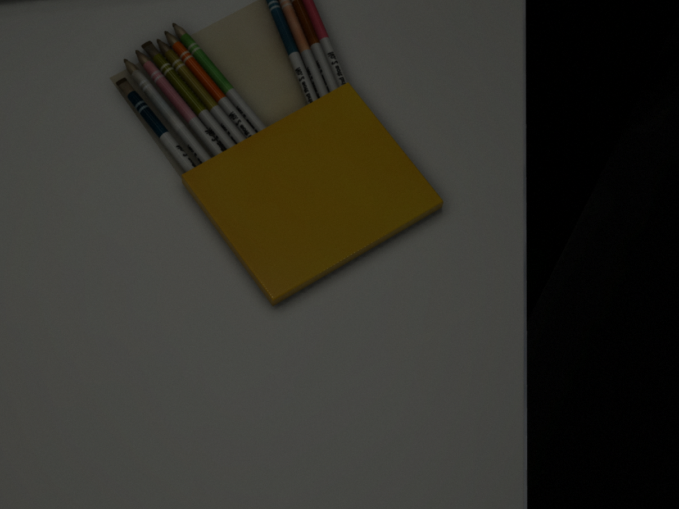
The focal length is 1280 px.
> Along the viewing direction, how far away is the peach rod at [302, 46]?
80.0 centimetres
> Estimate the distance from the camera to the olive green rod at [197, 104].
77.7 centimetres
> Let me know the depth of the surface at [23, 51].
79.5 centimetres
